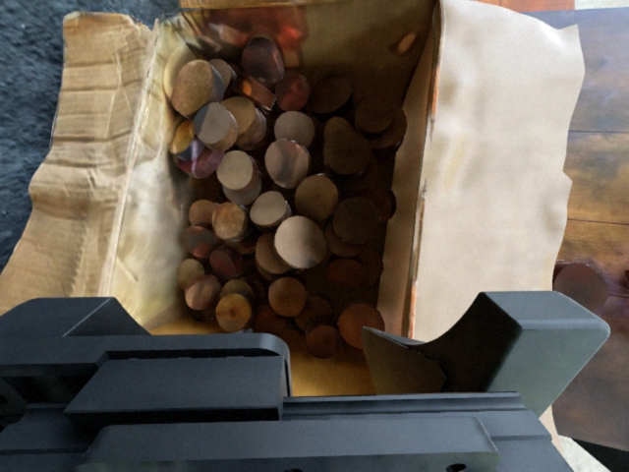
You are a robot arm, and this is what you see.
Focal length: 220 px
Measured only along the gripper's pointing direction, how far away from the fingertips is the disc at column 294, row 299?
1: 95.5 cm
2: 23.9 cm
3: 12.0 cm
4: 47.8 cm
3: 12.0 cm
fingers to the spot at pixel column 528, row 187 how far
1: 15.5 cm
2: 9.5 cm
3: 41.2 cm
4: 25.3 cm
4: 25.3 cm
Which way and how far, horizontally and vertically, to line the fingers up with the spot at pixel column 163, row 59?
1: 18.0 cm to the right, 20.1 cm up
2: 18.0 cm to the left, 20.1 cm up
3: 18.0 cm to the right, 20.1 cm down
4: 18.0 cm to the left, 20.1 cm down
2: 18.0 cm to the left, 20.1 cm up
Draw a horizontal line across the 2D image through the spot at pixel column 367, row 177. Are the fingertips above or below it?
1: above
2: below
2: below
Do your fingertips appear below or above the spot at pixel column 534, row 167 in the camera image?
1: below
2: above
1: below
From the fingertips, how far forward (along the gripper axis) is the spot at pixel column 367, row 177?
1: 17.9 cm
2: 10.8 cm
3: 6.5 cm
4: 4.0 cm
1: 17.9 cm
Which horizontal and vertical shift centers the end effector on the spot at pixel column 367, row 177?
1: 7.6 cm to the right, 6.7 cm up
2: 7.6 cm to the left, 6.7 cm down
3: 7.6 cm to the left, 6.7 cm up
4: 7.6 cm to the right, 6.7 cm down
1: 7.6 cm to the right, 6.7 cm up
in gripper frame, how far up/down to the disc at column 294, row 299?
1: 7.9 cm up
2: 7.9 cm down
2: 7.9 cm down
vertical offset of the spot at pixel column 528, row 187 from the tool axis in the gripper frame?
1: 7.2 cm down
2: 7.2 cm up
2: 7.2 cm up
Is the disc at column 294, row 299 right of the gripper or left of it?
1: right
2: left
2: left
